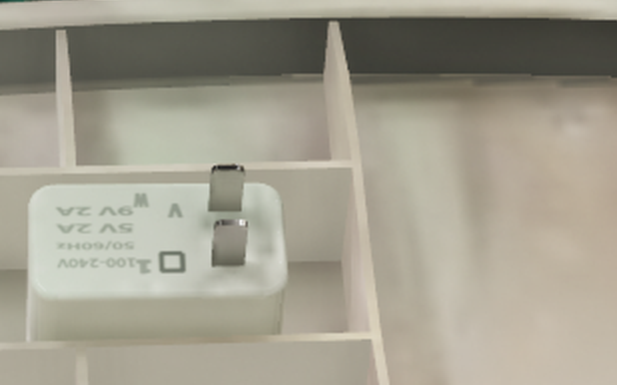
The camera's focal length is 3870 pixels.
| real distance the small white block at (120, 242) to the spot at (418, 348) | 3.1 in |
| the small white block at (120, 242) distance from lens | 29.2 in |
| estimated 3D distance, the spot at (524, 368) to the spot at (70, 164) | 4.0 in |
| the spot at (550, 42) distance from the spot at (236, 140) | 2.8 in |
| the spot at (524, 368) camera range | 31.1 in |
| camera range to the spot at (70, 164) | 30.4 in |
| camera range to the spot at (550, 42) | 32.5 in |
